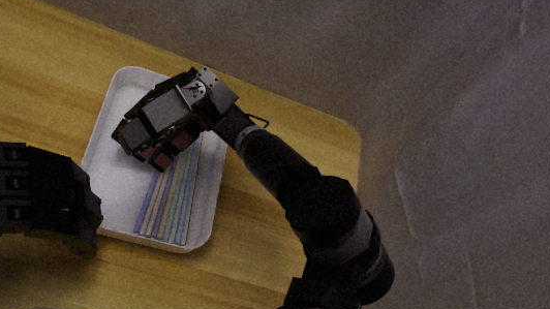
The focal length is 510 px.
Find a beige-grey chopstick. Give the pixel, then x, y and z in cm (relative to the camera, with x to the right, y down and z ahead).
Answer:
[156,205], at (-17.4, 7.5, 75.3)

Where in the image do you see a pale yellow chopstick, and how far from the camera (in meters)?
(161, 229), 0.737 meters

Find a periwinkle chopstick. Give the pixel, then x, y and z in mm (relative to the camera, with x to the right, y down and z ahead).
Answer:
[136,229], at (-195, 107, 724)

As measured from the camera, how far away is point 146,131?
1.910ft

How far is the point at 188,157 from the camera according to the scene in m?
0.816

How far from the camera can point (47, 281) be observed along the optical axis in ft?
2.155

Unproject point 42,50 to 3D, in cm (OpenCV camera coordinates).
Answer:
(-36.8, -16.6, 82.2)

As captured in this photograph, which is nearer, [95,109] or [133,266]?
[133,266]

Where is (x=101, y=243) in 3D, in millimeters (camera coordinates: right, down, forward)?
(-239, 123, 707)

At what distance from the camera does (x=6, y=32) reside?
0.814m

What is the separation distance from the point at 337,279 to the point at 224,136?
0.695ft

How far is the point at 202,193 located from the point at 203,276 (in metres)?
0.132

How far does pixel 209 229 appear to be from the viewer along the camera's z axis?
73.3 centimetres

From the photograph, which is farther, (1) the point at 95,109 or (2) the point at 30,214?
(1) the point at 95,109

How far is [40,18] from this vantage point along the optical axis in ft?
2.791

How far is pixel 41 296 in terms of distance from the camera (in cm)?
64.6

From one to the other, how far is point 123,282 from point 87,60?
375 mm

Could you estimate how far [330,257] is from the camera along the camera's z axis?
46.7 centimetres

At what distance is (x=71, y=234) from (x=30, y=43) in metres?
0.403

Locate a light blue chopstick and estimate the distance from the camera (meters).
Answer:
(189, 183), 0.793 meters

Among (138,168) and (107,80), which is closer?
(138,168)
